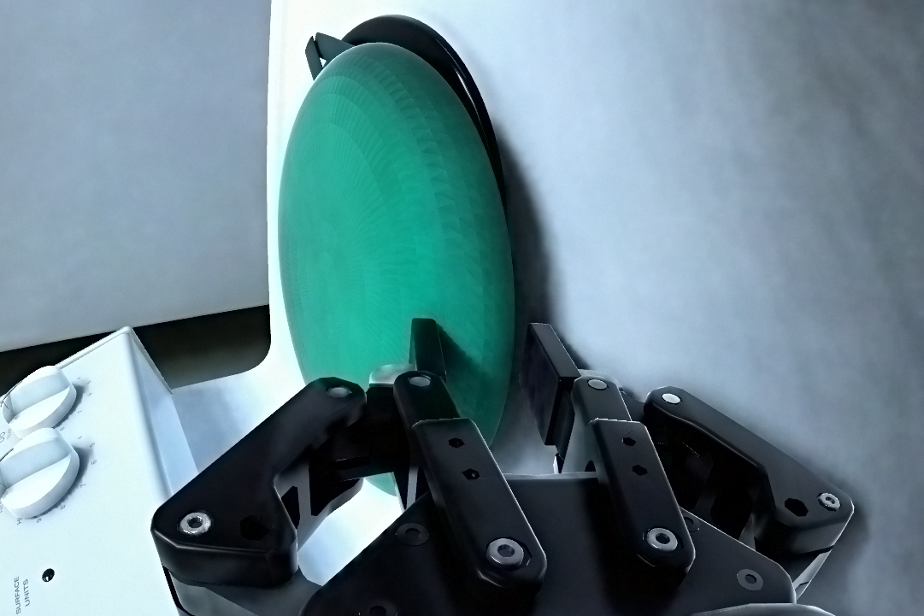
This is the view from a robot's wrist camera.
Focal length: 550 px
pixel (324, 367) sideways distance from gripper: left: 5.9cm
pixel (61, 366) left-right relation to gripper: left
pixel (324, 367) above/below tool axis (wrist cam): down: 4.7cm
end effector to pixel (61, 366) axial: 15.2cm
